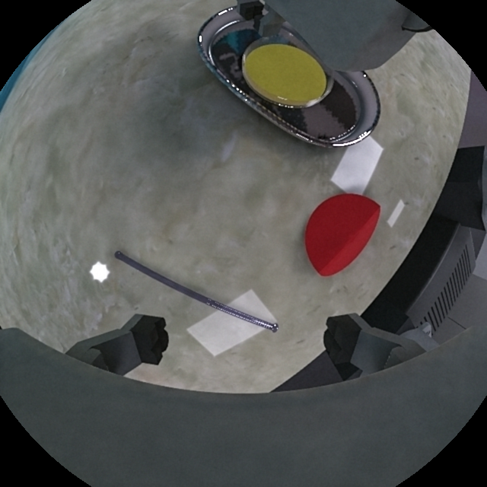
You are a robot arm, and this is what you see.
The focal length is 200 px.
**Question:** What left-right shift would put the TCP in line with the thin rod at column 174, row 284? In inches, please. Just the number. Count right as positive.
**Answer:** -2.5

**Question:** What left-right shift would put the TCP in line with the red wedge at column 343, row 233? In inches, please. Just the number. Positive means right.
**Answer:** 3.2

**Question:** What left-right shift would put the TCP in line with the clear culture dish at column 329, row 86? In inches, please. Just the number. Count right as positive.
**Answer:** 3.0

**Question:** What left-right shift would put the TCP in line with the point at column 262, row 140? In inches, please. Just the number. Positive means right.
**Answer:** 0.6

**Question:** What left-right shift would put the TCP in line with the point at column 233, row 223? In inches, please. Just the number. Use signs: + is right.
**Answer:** -0.4

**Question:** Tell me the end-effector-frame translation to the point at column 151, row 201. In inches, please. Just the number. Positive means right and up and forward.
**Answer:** -3.2, 2.6, 3.3

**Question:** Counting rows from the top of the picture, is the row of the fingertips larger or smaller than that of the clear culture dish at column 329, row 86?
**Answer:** larger

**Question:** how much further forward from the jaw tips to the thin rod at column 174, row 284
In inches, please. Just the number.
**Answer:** 3.2

